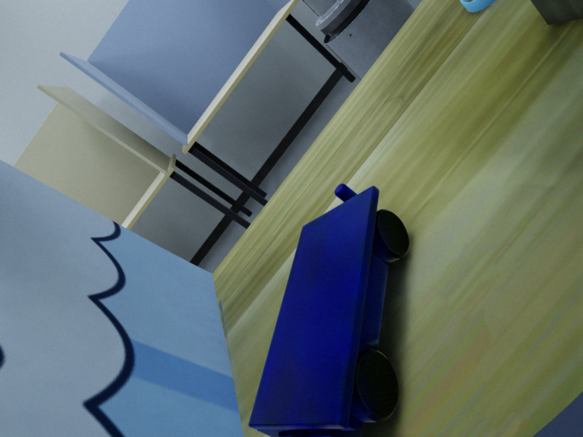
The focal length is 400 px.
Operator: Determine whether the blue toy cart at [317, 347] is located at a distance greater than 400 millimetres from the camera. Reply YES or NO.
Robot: NO
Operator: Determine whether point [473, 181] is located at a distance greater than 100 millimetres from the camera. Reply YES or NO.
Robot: YES
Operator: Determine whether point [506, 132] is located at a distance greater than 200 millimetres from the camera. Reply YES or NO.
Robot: YES
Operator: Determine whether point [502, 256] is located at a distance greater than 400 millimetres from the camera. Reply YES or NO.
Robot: NO
